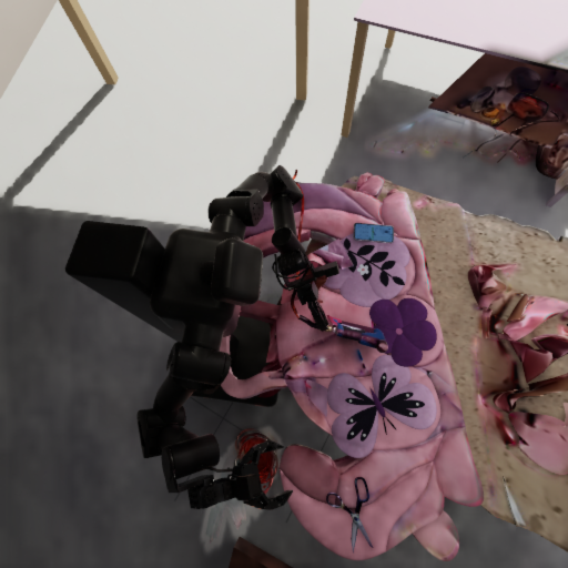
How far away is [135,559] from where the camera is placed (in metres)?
1.978

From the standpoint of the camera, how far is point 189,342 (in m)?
0.870

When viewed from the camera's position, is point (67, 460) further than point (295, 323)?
Yes

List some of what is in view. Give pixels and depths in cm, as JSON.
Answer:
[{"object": "dark handled scissors", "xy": [354, 533], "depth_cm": 110.0}, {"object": "blue pneumatic stapler", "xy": [344, 332], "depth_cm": 119.9}, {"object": "smartphone", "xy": [384, 236], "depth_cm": 144.0}]

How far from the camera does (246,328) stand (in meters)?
2.198

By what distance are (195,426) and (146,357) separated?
0.569m

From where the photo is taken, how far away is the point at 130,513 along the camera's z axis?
2060mm

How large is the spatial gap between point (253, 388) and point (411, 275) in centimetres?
74.8

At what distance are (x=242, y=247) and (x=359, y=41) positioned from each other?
82.16 inches

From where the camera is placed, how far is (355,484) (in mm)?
1137

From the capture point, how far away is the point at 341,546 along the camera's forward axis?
3.586ft

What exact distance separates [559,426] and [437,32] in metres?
2.096

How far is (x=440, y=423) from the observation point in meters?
1.207

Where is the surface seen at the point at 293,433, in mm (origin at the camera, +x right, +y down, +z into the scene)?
(58, 923, 2177)

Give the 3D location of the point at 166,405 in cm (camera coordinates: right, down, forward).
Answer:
(-32.8, 34.0, 98.6)

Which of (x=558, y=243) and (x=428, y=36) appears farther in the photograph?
(x=428, y=36)

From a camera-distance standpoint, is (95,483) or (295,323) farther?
(95,483)

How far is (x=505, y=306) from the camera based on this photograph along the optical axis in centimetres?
142.7
